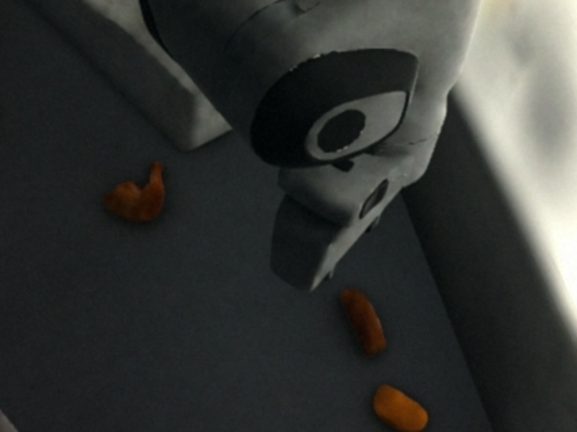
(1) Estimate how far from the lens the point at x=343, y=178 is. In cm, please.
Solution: Roughly 50.8 centimeters from the viewpoint.
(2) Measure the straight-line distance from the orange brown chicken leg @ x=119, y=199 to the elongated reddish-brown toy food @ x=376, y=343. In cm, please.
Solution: It comes to 26.2 centimeters.
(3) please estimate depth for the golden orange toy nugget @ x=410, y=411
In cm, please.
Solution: The camera is 62.4 centimeters from the golden orange toy nugget @ x=410, y=411.
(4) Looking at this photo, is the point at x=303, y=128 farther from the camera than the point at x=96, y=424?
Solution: No
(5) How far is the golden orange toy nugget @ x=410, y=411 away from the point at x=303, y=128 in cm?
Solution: About 30.8 centimeters, straight-line.
